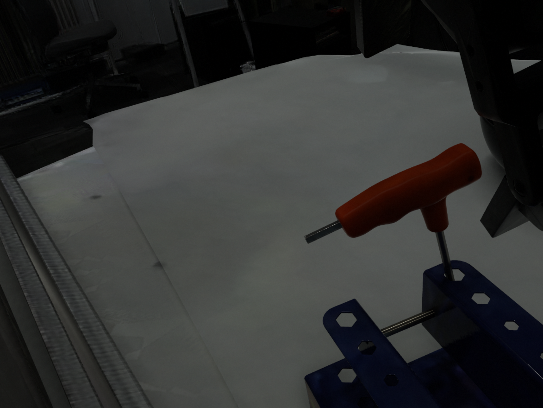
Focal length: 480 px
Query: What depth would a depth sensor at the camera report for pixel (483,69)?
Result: approximately 108 mm
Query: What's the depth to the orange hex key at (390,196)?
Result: approximately 228 mm
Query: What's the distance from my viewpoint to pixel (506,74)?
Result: approximately 107 mm
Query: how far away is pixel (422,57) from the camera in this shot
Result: approximately 784 mm
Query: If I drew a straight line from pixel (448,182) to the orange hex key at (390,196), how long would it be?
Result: approximately 29 mm
